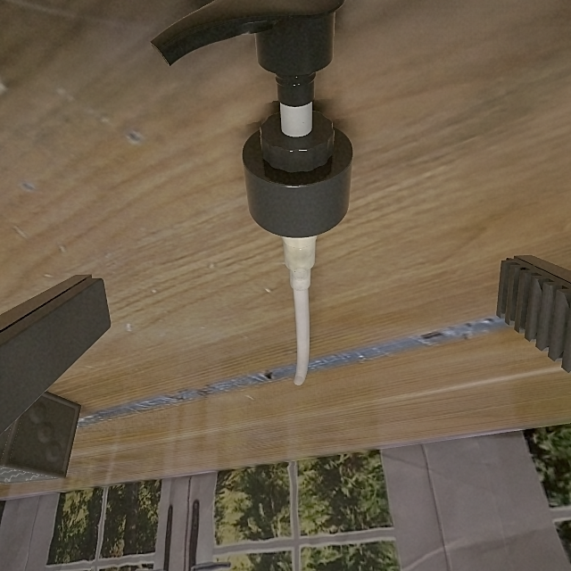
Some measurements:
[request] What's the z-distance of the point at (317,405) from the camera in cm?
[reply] 36.8 cm.
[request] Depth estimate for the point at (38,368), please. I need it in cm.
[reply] 7.0 cm.
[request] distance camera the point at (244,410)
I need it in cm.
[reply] 37.6 cm.
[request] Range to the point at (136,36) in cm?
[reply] 10.9 cm.
